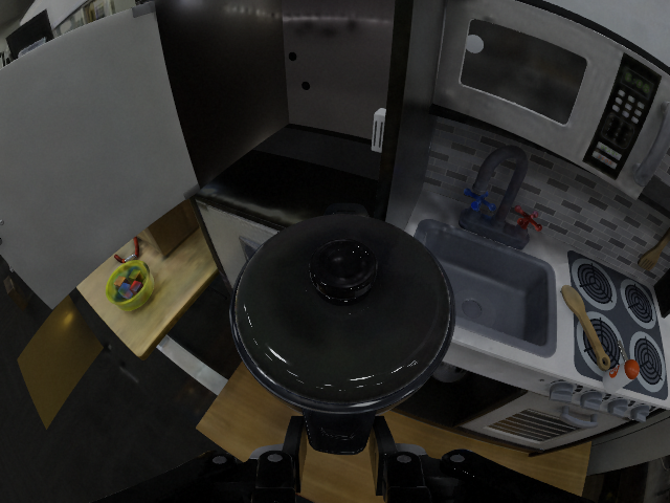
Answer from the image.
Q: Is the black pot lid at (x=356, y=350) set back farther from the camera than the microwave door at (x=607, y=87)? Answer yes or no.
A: no
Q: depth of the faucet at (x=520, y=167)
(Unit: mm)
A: Depth: 349 mm.
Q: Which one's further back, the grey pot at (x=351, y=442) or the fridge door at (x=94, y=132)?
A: The fridge door is further away.
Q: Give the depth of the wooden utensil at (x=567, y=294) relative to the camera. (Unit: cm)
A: Roughly 36 cm.
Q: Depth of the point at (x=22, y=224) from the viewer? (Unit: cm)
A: Depth: 19 cm.
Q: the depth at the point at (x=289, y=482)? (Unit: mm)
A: About 69 mm from the camera.
